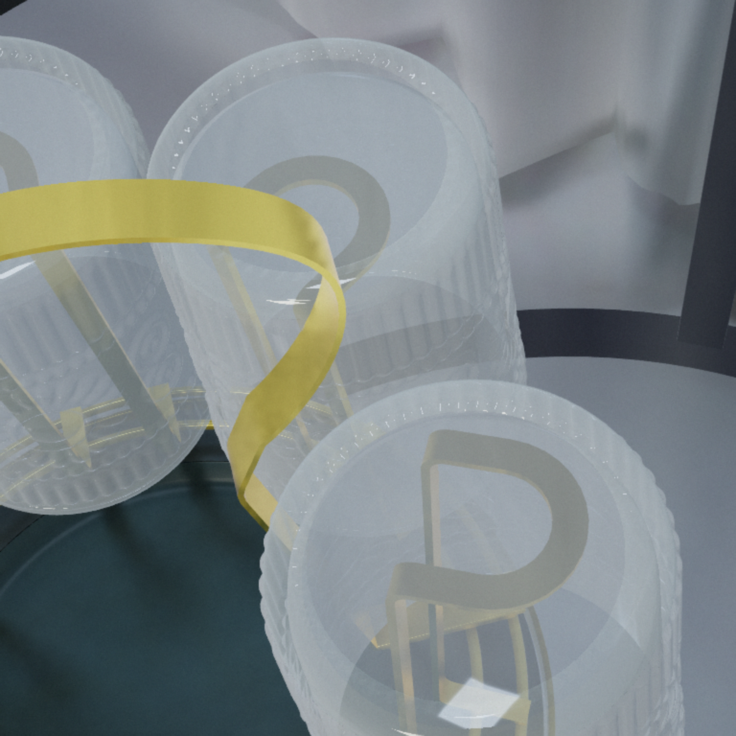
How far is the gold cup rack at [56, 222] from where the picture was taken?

22.0 cm

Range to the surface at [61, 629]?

41.1 cm

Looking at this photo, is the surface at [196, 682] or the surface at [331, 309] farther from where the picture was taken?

the surface at [196, 682]

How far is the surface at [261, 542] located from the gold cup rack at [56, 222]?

21.5 cm

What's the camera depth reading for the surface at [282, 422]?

27.4 cm

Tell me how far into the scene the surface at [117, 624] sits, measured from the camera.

41.1 cm

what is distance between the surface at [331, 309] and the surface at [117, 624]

18.8 cm

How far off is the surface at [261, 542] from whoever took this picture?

42.1 cm

